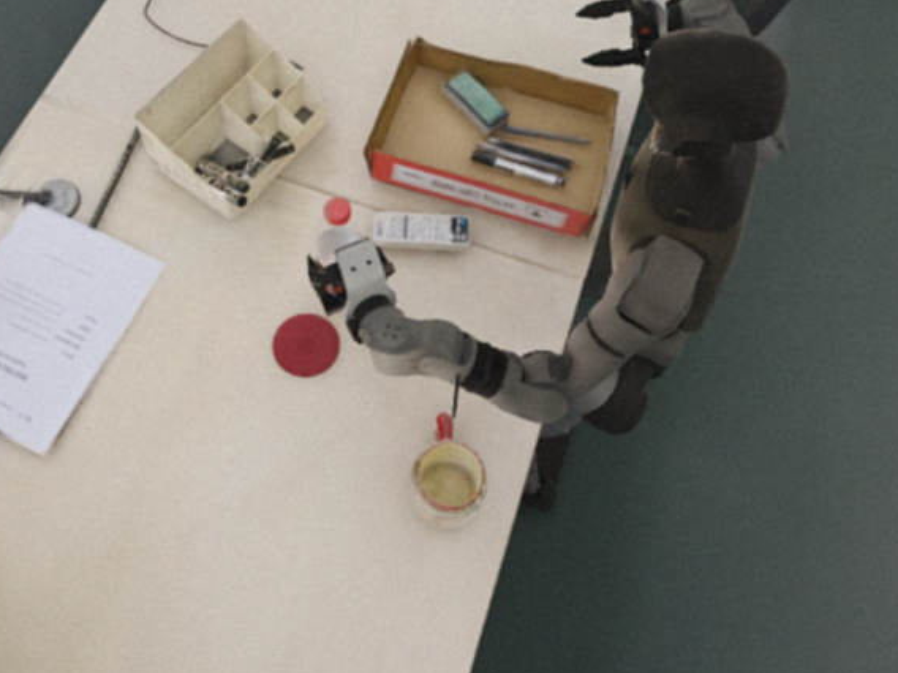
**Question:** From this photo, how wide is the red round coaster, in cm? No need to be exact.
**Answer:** 9

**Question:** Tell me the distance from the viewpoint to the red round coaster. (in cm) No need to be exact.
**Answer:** 126

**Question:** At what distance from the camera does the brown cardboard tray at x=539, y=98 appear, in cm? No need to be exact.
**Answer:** 148

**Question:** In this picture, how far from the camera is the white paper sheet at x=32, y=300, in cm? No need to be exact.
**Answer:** 124

